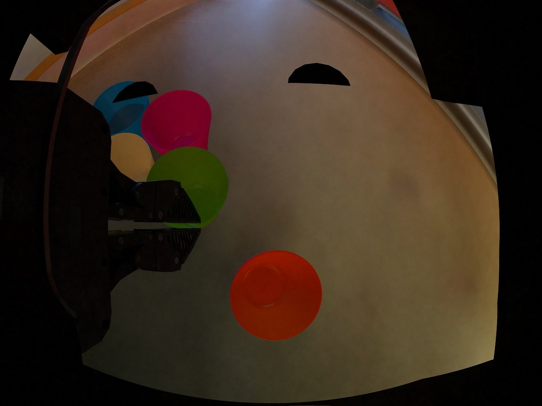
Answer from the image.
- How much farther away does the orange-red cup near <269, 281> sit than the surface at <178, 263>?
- 4.3 inches
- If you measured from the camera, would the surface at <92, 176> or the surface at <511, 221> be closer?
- the surface at <511, 221>
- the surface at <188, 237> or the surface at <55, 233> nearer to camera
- the surface at <55, 233>
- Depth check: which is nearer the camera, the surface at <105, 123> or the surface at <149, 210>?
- the surface at <105, 123>
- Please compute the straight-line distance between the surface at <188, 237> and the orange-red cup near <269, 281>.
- 5.0 inches
